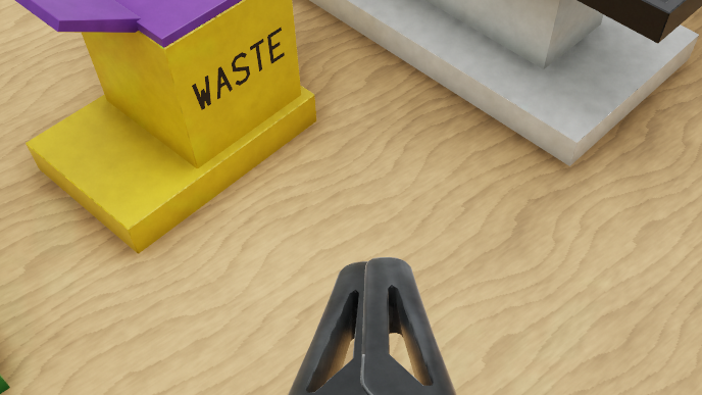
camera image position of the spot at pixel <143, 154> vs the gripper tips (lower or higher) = higher
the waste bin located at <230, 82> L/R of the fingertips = left
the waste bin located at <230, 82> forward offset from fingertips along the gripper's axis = 0.125 m
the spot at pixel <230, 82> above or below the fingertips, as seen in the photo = above
